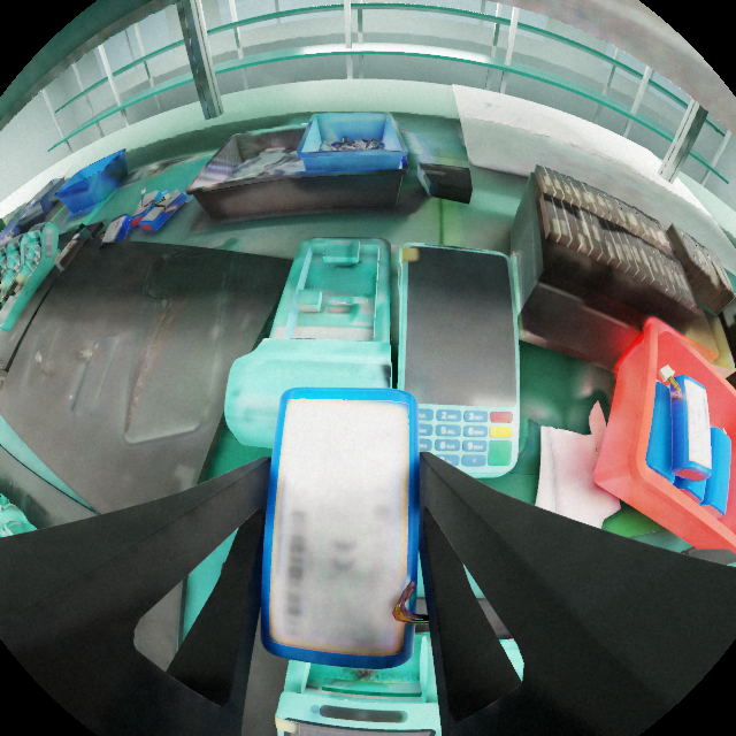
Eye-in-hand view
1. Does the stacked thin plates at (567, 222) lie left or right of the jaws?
right
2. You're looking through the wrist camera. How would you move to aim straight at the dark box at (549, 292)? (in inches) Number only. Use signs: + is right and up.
(+4.8, +1.7)
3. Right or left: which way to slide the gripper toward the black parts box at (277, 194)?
left
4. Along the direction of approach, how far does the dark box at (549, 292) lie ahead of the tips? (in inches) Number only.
4.6
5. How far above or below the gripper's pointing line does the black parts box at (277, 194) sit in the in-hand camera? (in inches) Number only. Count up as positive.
+5.2
